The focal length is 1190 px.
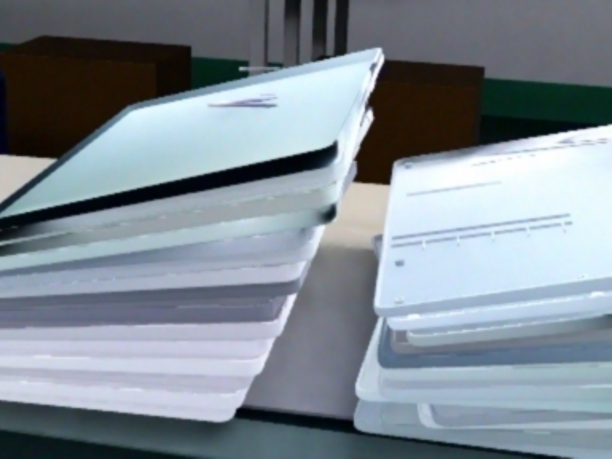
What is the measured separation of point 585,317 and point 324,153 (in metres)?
0.143

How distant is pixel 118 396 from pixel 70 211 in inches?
3.98

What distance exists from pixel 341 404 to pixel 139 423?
10.7 centimetres

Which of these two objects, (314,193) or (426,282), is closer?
(314,193)

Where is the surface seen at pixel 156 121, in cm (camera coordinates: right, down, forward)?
(-9.7, -7.0, 77.5)

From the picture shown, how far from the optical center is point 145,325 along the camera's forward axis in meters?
0.598

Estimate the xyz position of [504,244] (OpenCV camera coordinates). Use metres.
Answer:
(0.106, 0.008, 0.639)

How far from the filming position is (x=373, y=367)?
2.034 feet

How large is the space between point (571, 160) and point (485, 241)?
152 mm

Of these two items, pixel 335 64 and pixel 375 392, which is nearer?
pixel 375 392

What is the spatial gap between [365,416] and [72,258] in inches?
6.73

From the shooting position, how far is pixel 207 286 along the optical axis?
0.591m

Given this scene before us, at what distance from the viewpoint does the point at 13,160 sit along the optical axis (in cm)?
107.4

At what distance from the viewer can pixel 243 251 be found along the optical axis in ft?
1.878

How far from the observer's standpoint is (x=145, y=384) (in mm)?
626

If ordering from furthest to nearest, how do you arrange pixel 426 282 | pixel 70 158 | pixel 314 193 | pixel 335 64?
pixel 335 64
pixel 70 158
pixel 426 282
pixel 314 193

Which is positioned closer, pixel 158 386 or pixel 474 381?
pixel 474 381

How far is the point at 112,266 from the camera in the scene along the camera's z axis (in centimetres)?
59.2

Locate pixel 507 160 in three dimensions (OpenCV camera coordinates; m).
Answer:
(0.135, -0.046, 0.798)

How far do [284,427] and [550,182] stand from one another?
0.236 metres

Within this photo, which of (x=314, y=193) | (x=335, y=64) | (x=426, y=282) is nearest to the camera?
(x=314, y=193)

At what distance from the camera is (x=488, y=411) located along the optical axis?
582 millimetres

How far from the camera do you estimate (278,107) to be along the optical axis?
72.2cm
